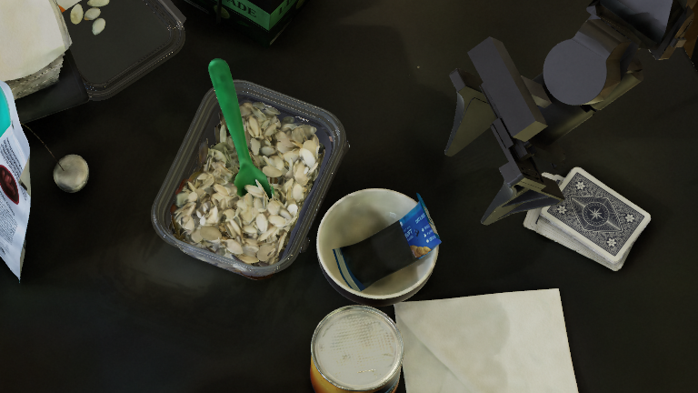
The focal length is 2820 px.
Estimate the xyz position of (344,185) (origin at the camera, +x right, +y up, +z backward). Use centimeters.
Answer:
(-0.4, 1.1, -272.7)

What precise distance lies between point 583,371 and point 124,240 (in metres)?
0.453

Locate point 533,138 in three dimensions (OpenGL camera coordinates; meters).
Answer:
(0.162, 0.051, -2.489)

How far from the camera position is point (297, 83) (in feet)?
9.102

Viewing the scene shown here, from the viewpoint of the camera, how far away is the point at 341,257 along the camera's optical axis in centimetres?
266.5

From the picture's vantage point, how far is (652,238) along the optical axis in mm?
2715

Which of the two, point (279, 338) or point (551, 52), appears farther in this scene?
point (279, 338)

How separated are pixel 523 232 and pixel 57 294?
0.448m

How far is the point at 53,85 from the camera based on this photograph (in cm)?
271.9

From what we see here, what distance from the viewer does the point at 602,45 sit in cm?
239.9

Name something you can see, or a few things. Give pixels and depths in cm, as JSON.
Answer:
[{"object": "playing card", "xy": [611, 227], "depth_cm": 270.3}, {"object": "green spoon", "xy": [242, 178], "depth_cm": 267.5}, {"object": "packet", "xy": [409, 234], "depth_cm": 264.6}]

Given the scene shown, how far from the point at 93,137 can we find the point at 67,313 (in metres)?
0.187

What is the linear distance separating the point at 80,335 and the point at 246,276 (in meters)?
0.166

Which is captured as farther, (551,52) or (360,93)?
(360,93)

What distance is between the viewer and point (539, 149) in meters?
2.491

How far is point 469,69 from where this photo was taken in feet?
9.151

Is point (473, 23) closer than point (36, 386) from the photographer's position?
No

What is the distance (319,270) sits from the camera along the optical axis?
268.5 cm
